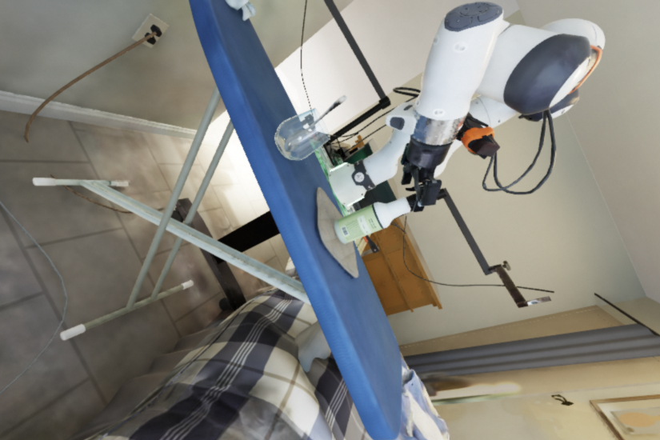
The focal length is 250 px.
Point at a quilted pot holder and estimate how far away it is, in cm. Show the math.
Position in the image: (345, 261)
Opposite edges: (316, 191), (351, 275)
Size in the image = sqrt((351 - 316)^2 + (275 - 191)^2) = 91 px
Physical size: about 22.9 cm
Depth = focal length * physical size / size in the image = 250 * 22.9 / 91 = 62.9 cm
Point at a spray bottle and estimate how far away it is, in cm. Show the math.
Position in the image: (356, 230)
Opposite edges: (336, 234), (408, 203)
Size in the image = sqrt((408 - 336)^2 + (234 - 203)^2) = 78 px
Physical size: about 18.8 cm
Depth = focal length * physical size / size in the image = 250 * 18.8 / 78 = 60.3 cm
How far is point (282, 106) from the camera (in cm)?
68.8
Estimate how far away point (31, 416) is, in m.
0.682
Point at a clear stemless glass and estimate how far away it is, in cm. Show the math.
Position in the image: (296, 140)
Opposite edges: (292, 117), (310, 153)
Size in the image = sqrt((310 - 292)^2 + (153 - 117)^2) = 40 px
Physical size: about 8.2 cm
Depth = focal length * physical size / size in the image = 250 * 8.2 / 40 = 51.2 cm
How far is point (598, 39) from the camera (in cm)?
48.1
